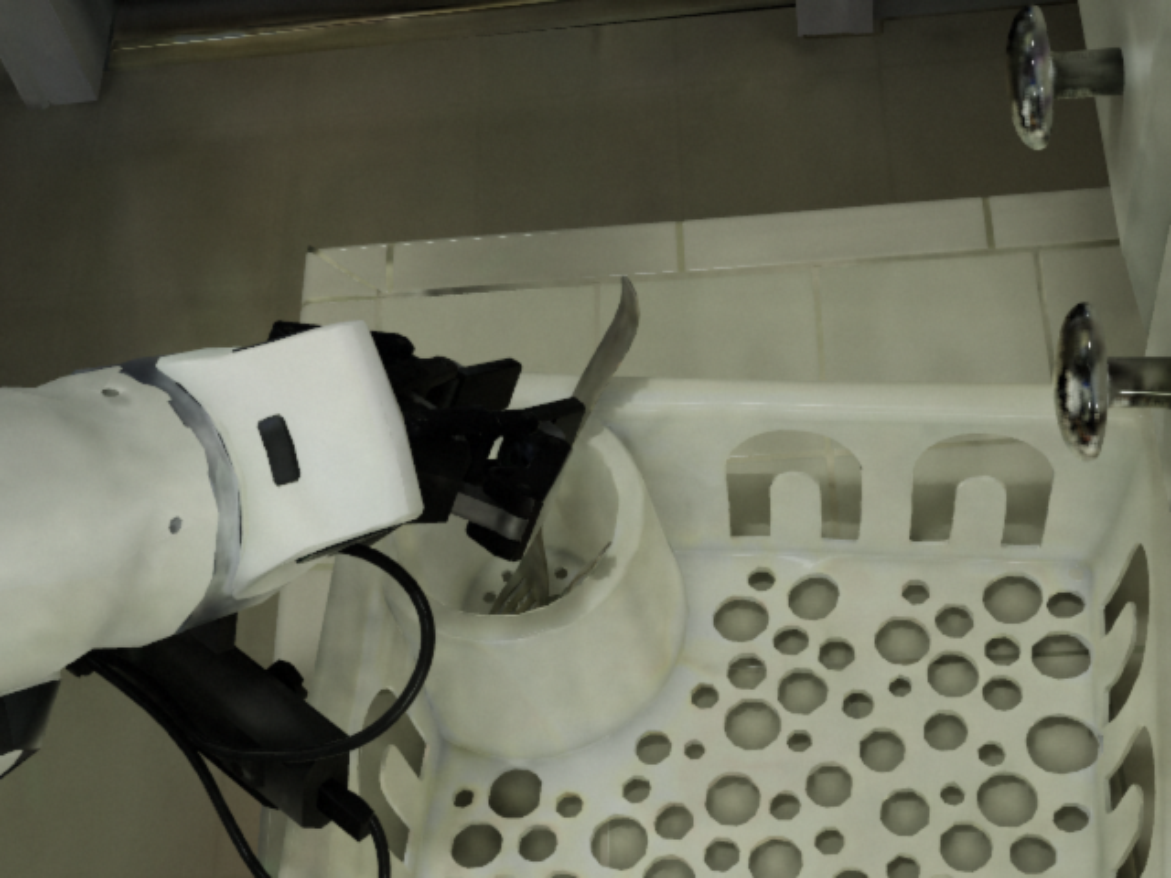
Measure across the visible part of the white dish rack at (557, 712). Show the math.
True size: about 19.3 cm
Opposite edges: (771, 380), (771, 839)
Size in the image = 839 - 380 = 459 px
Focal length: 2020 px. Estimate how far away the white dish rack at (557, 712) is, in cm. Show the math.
Depth = focal length * true size / size in the image = 2020 * 19.3 / 459 = 84.9 cm
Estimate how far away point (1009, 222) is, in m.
1.012
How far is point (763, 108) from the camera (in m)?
2.263
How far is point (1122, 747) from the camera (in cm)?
80.9
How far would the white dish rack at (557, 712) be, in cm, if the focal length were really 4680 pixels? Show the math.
Depth = focal length * true size / size in the image = 4680 * 19.3 / 459 = 196.8 cm
